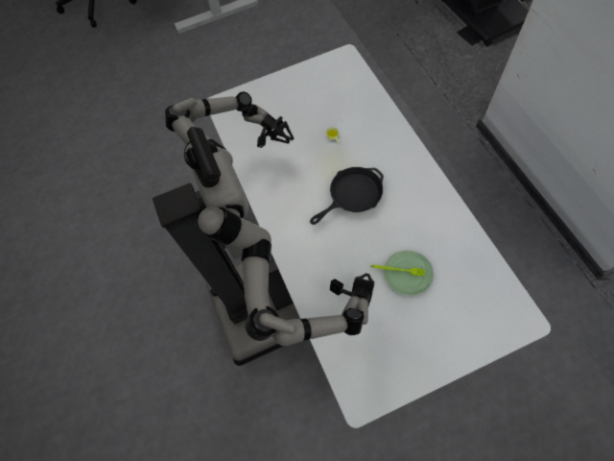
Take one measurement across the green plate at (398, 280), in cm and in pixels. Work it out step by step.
Physical size ≈ 17.5 cm
Opposite edges: (409, 250), (409, 294)
Size in pixels = 294 - 250 = 44 px
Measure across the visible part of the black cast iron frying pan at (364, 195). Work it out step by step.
Physical size ≈ 18.8 cm
Opposite edges: (339, 171), (350, 212)
Size in pixels = √((350 - 339)² + (212 - 171)²) = 42 px
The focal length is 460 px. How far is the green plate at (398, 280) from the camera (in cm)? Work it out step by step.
Depth = focal length · physical size / size in pixels = 460 · 17.5 / 44 = 183.0 cm
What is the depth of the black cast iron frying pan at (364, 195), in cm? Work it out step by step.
Depth = focal length · physical size / size in pixels = 460 · 18.8 / 42 = 205.9 cm
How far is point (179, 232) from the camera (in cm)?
145.7
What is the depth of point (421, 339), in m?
1.657
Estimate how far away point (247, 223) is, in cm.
138.1
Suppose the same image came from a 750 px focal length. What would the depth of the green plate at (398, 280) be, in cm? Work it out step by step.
Depth = focal length · physical size / size in pixels = 750 · 17.5 / 44 = 298.3 cm
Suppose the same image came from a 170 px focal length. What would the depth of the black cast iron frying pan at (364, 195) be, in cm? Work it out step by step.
Depth = focal length · physical size / size in pixels = 170 · 18.8 / 42 = 76.1 cm
